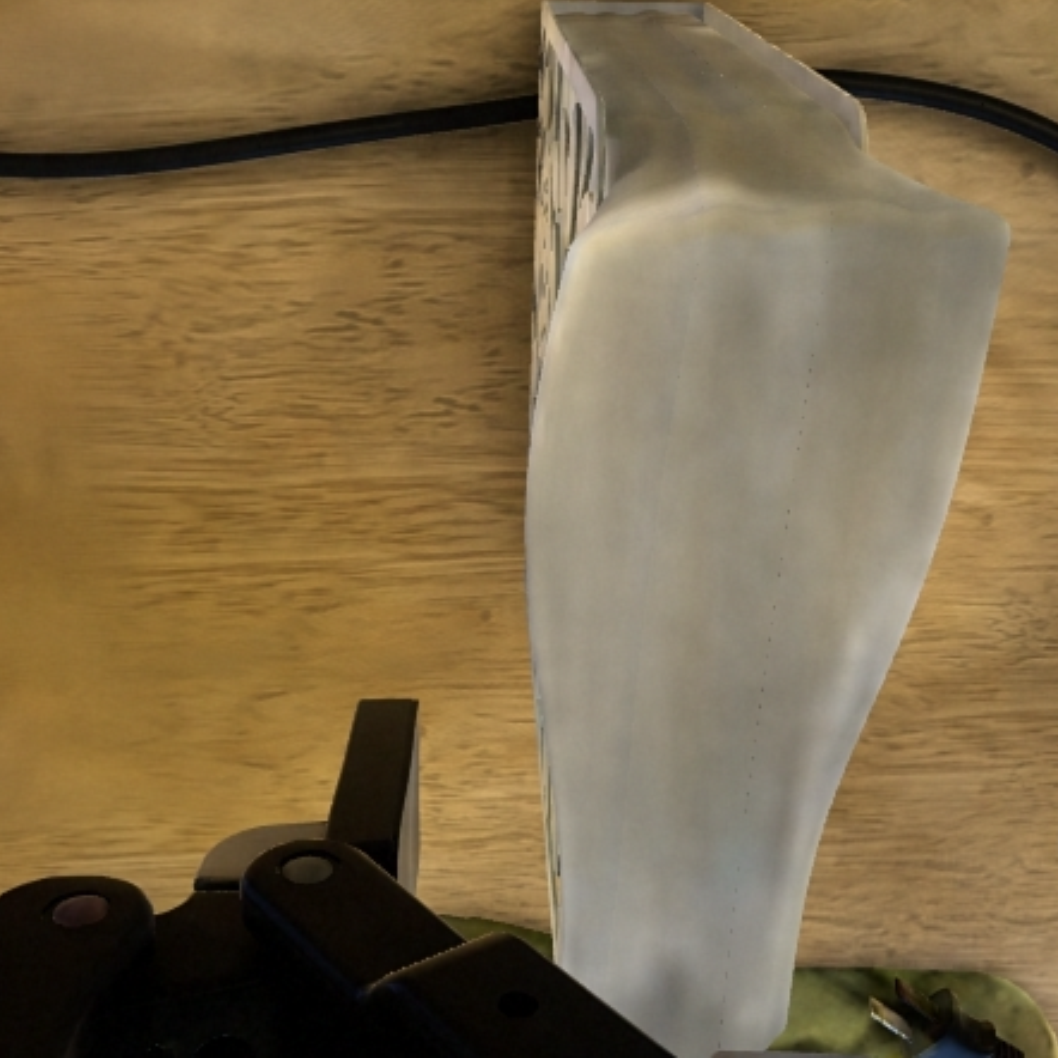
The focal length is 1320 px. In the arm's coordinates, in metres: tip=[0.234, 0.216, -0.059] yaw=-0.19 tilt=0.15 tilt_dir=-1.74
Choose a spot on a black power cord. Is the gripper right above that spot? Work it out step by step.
Black power cord: at (393, 130)
Spot straight below the gripper: (707, 675)
Offset right in the picture ≈ -0.054 m
Offset up in the picture ≈ 0.051 m
Picture right, in the arm's axes = (cos(yaw), sin(yaw)) = (cos(-0.19), sin(-0.19)) = (0.982, -0.189)
Picture up, in the arm's axes = (-sin(yaw), cos(yaw)) = (0.189, 0.982)
Move = offset right × picture right + offset up × picture up = -0.054 × (0.982, -0.189) + 0.051 × (0.189, 0.982) = (-0.043, 0.060) m
Goal = tip + move = (0.234, 0.216) + (-0.043, 0.060) = (0.191, 0.276) m
Length of the move = √((-0.043)² + 0.060²) = 0.074 m
Lined up (within 0.02 m)? 0.074 ≥ 0.02, so no
